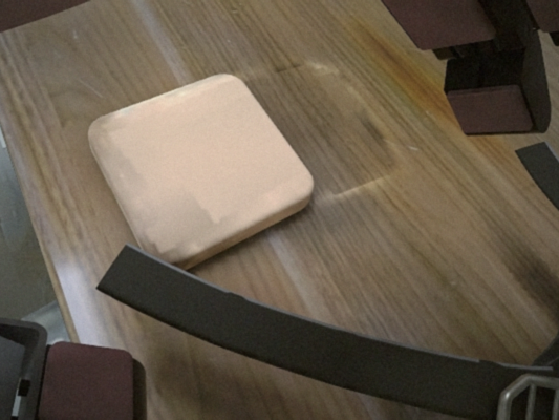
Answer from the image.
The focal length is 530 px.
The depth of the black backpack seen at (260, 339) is 20.0 cm.
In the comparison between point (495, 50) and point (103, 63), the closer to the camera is point (495, 50).
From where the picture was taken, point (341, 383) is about 19.4 cm away.
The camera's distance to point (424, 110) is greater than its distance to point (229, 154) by 6.5 cm.
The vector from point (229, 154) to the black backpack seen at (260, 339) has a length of 12.4 cm.
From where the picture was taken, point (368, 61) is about 37.8 cm away.
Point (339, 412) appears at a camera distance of 23.9 cm.
